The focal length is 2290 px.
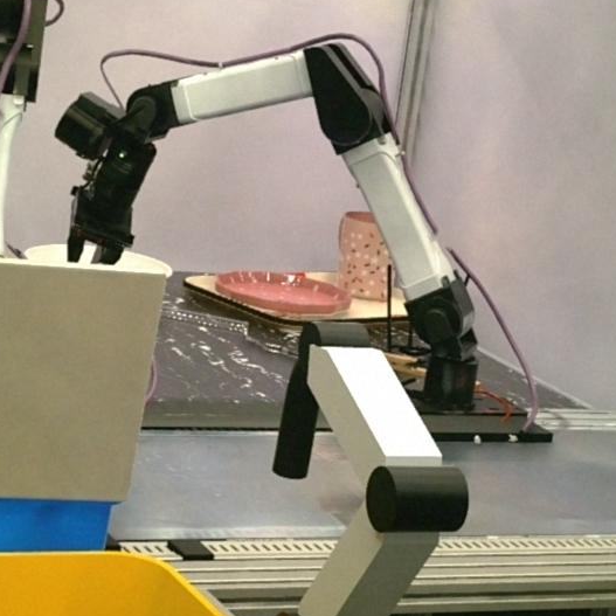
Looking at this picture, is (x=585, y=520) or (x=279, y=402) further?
(x=279, y=402)

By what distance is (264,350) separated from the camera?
2.983 m

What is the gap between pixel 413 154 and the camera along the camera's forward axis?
11.739 ft

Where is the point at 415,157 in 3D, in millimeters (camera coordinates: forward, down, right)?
(3571, -235, 168)

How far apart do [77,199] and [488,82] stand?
78.1 cm

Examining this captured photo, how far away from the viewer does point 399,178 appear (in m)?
2.722

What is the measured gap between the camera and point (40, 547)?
198.1 centimetres

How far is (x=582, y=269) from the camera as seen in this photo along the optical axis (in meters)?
3.135

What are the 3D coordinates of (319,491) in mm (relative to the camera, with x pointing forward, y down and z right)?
(2386, 191, 12)

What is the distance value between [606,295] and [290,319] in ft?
1.401

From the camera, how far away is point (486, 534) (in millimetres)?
2314

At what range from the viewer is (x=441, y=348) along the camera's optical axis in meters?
2.718

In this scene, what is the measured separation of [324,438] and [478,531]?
325mm

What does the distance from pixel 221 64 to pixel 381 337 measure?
556 millimetres

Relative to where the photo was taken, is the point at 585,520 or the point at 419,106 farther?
the point at 419,106

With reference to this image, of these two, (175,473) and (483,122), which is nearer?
(175,473)

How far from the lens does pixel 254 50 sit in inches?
135.64

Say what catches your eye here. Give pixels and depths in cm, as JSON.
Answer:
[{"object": "pink round plate", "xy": [270, 292], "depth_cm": 329.8}]
